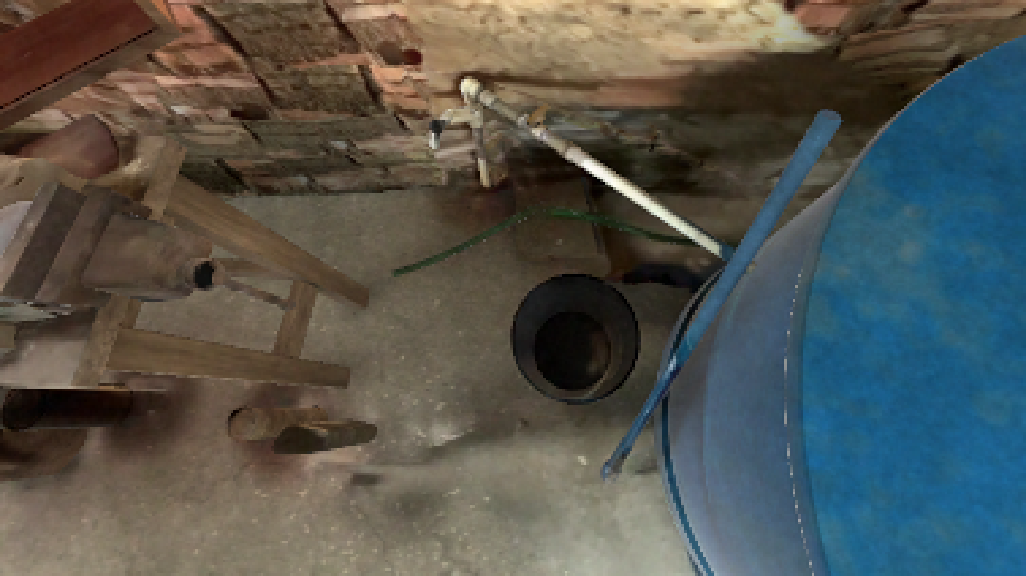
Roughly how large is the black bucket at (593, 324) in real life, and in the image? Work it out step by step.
Real size ~ 24.7 cm
Edges: (575, 275), (575, 404)
Apparent size = 404 - 275 = 129 px
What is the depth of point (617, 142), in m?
1.184
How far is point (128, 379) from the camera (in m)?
1.220
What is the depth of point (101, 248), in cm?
42.7
